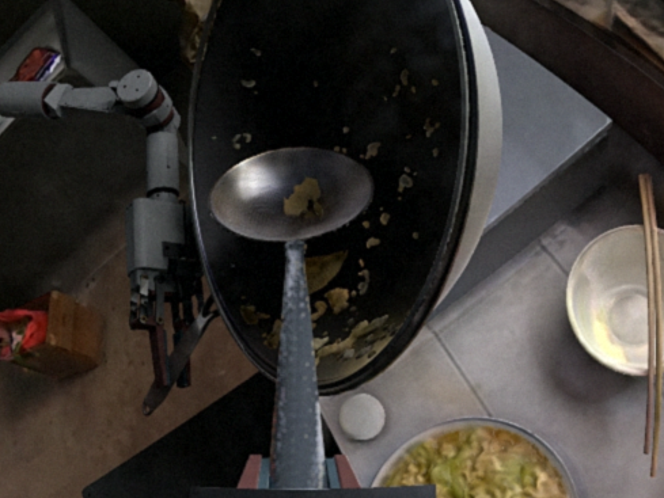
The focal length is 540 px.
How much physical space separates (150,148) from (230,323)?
0.277 metres

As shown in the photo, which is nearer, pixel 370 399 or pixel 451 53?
pixel 451 53

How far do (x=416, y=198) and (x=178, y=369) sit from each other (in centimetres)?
29.6

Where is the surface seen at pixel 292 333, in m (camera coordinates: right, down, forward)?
(-0.018, 0.038, 0.242)

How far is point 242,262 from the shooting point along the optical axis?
0.493 meters

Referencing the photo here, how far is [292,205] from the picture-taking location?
1.362ft

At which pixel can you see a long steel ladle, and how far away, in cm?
[340,182], 43.1 cm

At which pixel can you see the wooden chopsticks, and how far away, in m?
(655,443), 0.334 m

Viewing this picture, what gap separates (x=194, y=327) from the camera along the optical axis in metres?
0.495

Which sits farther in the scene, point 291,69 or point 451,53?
point 291,69

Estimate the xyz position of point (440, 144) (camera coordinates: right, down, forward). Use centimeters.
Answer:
(7.8, -7.5, 37.6)

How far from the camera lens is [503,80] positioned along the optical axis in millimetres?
486

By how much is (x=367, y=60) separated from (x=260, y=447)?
70.6cm

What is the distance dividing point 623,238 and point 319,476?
1.237ft

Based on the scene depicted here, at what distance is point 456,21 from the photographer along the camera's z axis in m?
0.223

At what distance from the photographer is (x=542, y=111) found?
453 millimetres

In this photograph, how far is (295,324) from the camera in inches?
9.79

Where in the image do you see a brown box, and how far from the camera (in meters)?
(80, 341), 1.627 meters

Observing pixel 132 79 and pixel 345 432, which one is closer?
pixel 345 432

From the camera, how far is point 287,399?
19.2cm

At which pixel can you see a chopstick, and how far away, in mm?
[651, 305], 377 mm
